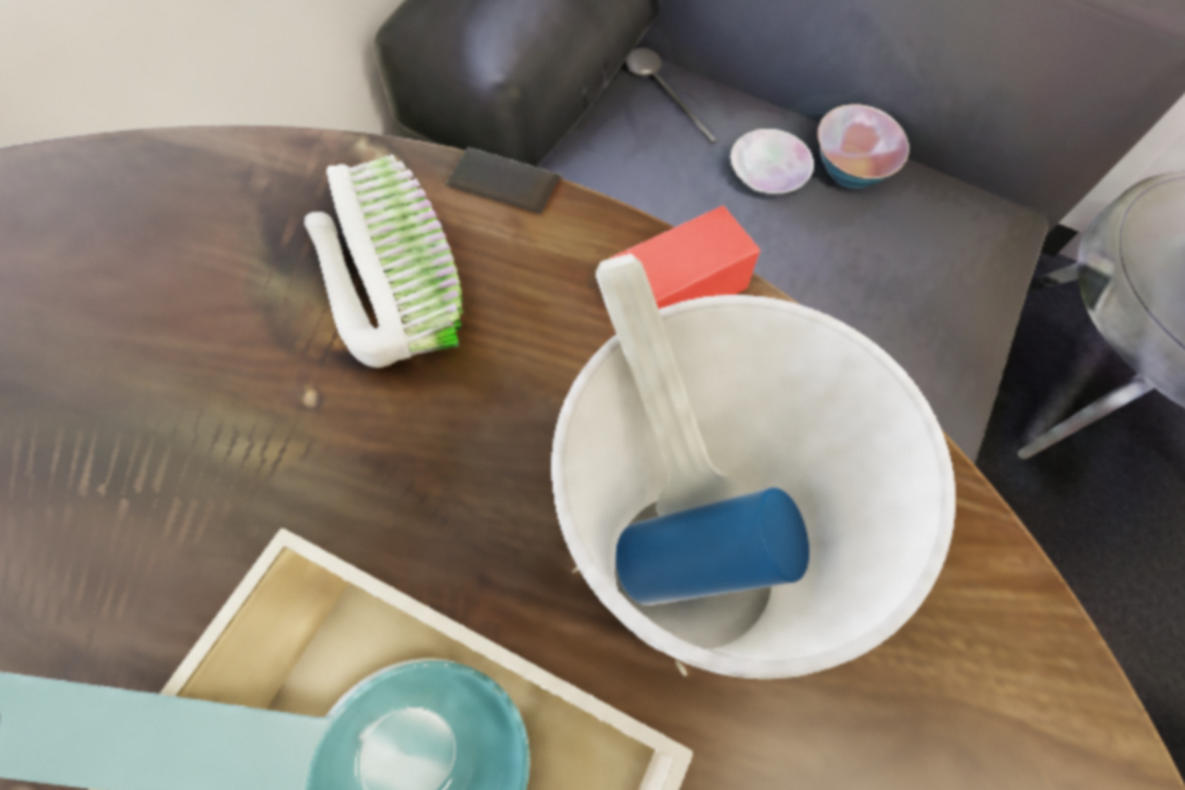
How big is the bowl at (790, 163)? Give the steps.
Actual size: about 15.6 cm
Edge pixels: (731, 161), (813, 161)
Apparent size = 813 - 731 = 82 px
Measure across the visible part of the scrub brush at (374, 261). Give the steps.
Actual size: about 5.4 cm
Edge pixels: (325, 277), (445, 240)
Apparent size = sqrt((445 - 325)^2 + (277 - 240)^2) = 126 px
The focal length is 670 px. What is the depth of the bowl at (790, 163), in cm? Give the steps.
Depth = focal length * actual size / apparent size = 670 * 15.6 / 82 = 127.5 cm
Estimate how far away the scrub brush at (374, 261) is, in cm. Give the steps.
Depth = focal length * actual size / apparent size = 670 * 5.4 / 126 = 28.7 cm
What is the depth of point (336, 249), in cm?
29.2
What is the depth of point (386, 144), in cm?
33.6
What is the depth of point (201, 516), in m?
0.252
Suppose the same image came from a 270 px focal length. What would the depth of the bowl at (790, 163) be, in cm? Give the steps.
Depth = focal length * actual size / apparent size = 270 * 15.6 / 82 = 51.4 cm
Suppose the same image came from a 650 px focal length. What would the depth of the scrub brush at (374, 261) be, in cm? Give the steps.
Depth = focal length * actual size / apparent size = 650 * 5.4 / 126 = 27.9 cm
